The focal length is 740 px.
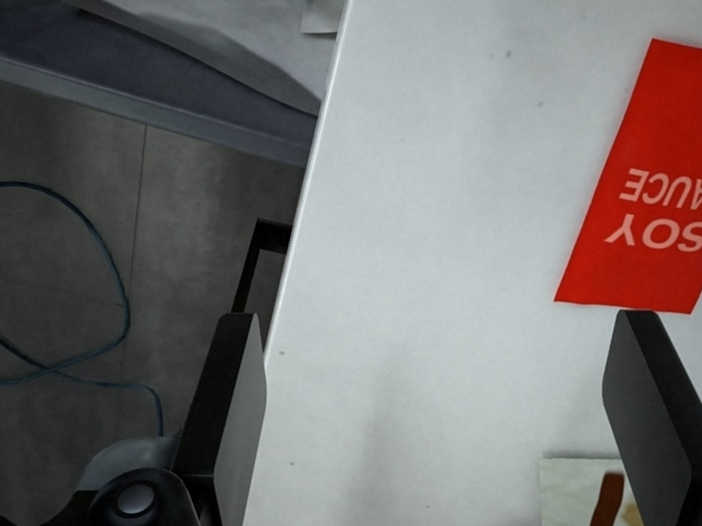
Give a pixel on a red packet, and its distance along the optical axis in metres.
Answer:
(679, 97), 0.199 metres

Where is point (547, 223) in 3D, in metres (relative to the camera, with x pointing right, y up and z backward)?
(0.061, 0.012, -0.225)

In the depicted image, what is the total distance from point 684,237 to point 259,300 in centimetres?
112.9

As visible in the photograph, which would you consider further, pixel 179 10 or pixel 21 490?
pixel 21 490

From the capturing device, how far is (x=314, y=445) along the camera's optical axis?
281 mm

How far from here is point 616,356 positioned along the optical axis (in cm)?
12.6

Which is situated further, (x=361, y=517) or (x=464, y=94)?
(x=361, y=517)

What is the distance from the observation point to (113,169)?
1.186 m

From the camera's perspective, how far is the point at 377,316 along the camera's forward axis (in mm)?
247

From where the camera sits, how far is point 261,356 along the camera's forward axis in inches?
5.26

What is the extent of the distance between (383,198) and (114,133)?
3.339ft

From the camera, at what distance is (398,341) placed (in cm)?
25.3

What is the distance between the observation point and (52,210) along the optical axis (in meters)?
1.232

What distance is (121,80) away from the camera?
546 mm

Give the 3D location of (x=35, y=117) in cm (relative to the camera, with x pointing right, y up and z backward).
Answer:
(-47.4, 21.9, -114.4)

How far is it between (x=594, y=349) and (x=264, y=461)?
13.2cm

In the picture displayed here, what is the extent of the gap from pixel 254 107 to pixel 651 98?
40.9 centimetres
